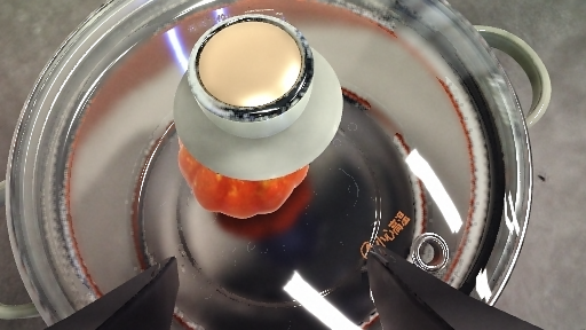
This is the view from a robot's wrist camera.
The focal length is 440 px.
At what distance from the camera does the green pot @ (x=513, y=44) appear in mm?

239

Relative move from jaws to the spot at pixel (x=252, y=148) in mm? Count left and up and forward as positive.

(9, 23, 50)

If I want the jaws centered on the green pot @ (x=513, y=44) vertically in the wrist view, how far up or down do I go in mm? Positive means up.

60

what's the forward distance to the spot at pixel (x=334, y=111) from the fingertips along the tool axis
[mm]

61

